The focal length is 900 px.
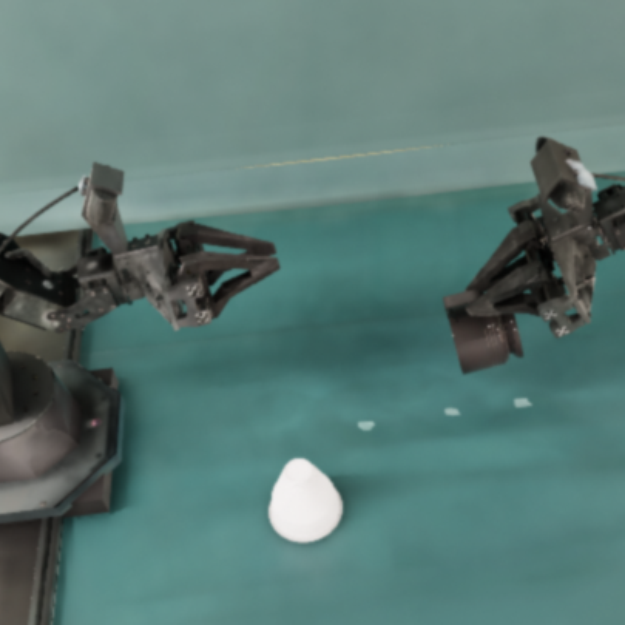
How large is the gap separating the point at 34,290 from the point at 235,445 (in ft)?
1.00

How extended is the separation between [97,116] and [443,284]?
0.50m

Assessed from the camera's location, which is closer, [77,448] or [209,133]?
[77,448]

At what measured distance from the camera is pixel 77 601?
0.93 m

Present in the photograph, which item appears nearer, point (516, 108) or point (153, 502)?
point (153, 502)

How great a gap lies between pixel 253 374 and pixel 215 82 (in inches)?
14.91

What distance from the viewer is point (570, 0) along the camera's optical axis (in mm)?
1124

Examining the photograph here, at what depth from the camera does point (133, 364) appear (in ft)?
3.73

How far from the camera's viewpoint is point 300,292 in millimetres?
1195

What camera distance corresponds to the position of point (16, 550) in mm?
977

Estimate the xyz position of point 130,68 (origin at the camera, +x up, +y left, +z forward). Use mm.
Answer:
(303, 226, 1153)

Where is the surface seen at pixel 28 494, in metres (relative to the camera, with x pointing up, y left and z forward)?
(-0.194, 0.301, 0.966)

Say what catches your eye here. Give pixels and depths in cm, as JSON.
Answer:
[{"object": "dark handled container", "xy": [479, 338], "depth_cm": 91.3}, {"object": "white cup", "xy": [297, 500], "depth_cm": 91.5}]

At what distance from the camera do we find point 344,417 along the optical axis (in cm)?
105.2

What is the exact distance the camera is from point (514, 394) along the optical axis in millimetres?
1051

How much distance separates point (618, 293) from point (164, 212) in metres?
0.63

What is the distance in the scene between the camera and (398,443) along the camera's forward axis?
1.02m

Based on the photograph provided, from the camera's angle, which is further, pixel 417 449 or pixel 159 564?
pixel 417 449
